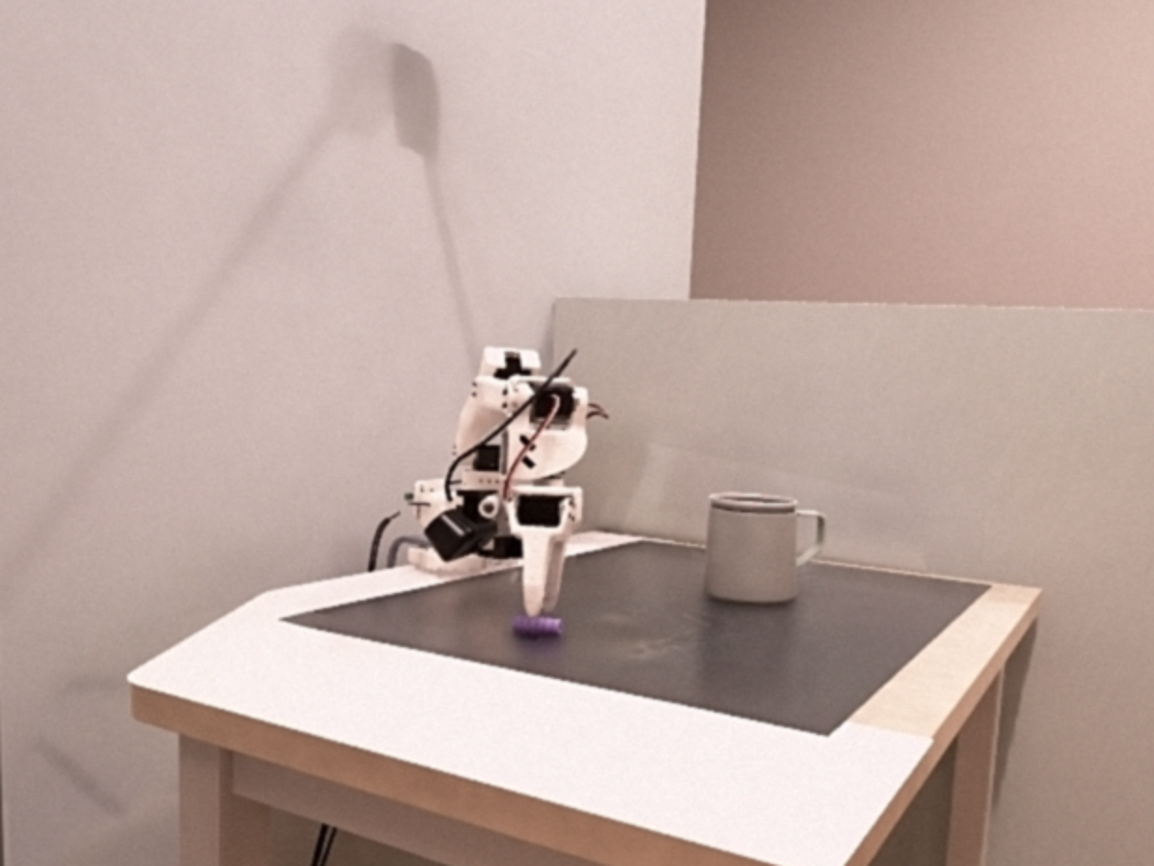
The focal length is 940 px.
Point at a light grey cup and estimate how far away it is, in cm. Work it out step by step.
Position in the image: (743, 554)
Edges: (705, 545), (817, 553)
Size in pixels = √((817 − 705)² + (553 − 545)²) = 112 px
Actual size ≈ 11.3 cm
Distance = focal length × actual size / size in pixels = 940 × 11.3 / 112 = 94.8 cm
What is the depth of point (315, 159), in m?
0.939
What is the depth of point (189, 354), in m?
0.840
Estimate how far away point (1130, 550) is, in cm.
103.8
